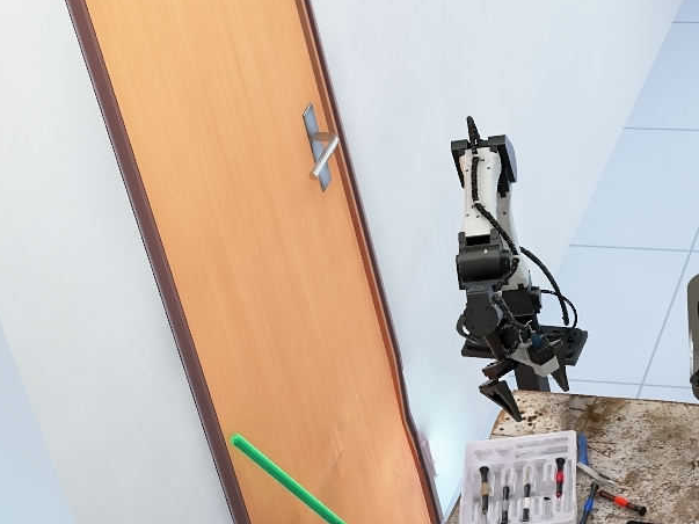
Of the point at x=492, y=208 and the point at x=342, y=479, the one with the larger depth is the point at x=342, y=479.
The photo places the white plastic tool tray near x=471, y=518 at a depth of 4.19 meters.
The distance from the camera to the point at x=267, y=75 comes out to 4.39 meters.
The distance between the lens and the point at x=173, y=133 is 4.09 meters.
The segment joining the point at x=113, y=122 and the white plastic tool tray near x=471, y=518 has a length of 0.88 meters.
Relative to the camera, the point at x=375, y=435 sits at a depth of 4.93 meters.
